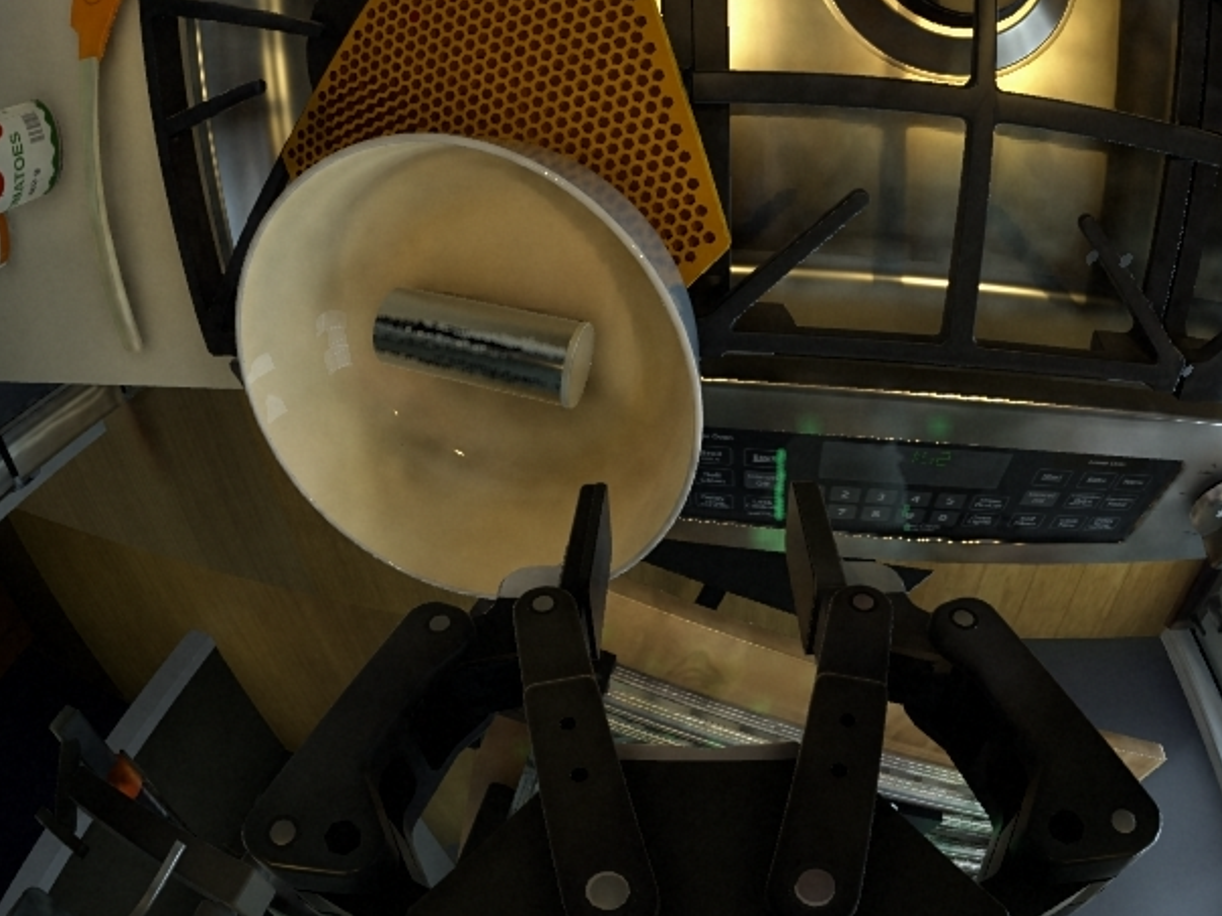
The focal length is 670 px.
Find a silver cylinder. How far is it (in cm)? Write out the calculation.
Pixel: (487, 361)
Endpoints: (473, 384), (492, 304)
Size in the image = √((492 − 473)² + (384 − 304)²) = 82 px
True size ≈ 3.1 cm
Distance from the camera = focal length × true size / size in the image = 670 × 3.1 / 82 = 25.3 cm
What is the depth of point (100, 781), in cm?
25.2
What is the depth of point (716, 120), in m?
0.244
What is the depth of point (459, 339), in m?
0.233
